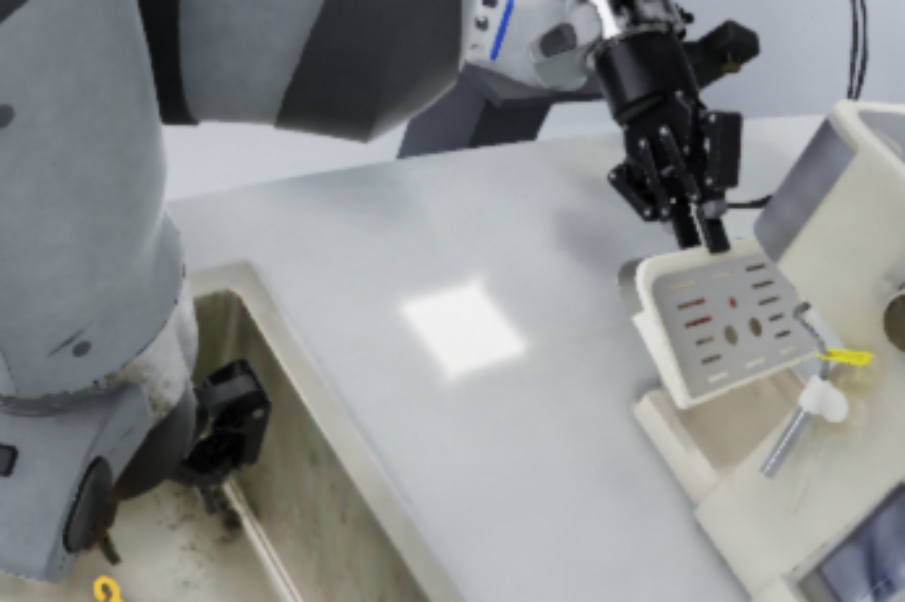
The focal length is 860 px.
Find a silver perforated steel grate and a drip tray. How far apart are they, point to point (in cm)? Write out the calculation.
Silver perforated steel grate: pixel (721, 290), depth ≈ 62.2 cm
Drip tray: pixel (629, 287), depth ≈ 59.0 cm
Gap in the image plane ≈ 7.9 cm
Depth gap = 62.2 - 59.0 = 3.2 cm
Total distance = √(gap in the image plane² + depth gap²) = √(7.9² + 3.2²) = 8.5 cm
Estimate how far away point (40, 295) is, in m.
0.20
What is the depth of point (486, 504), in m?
0.54
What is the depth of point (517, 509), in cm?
54.6
